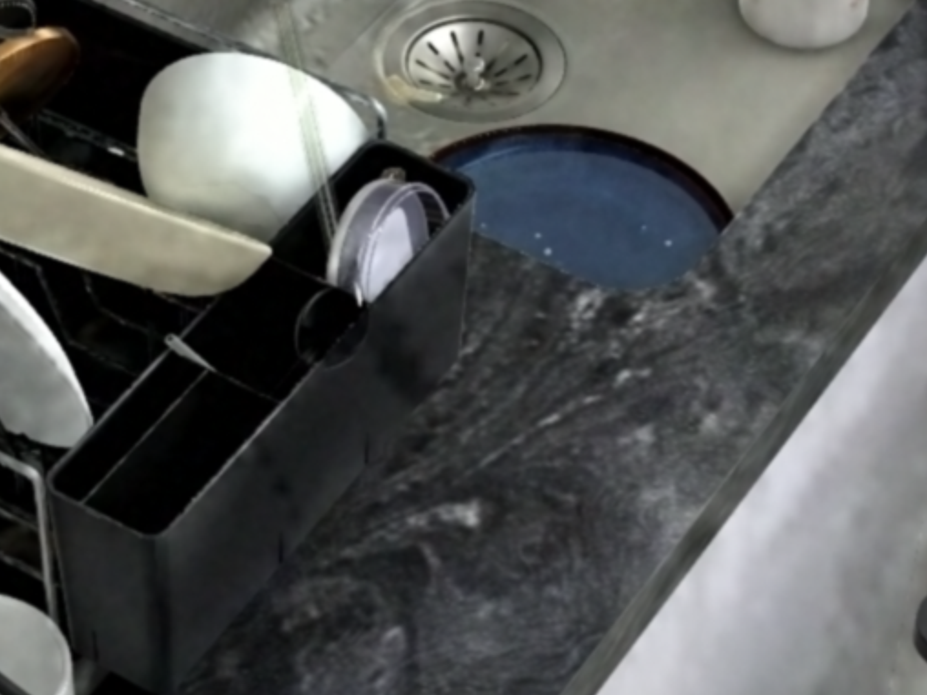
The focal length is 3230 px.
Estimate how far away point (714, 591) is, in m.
1.69
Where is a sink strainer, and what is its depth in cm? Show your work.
Position in the image: (471, 59)
Endpoints: (407, 65), (539, 65)
Apparent size = 539 - 407 = 132 px
Real size ≈ 8.3 cm
Depth = focal length × real size / apparent size = 3230 × 8.3 / 132 = 203.1 cm
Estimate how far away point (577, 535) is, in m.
1.56
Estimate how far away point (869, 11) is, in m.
2.07
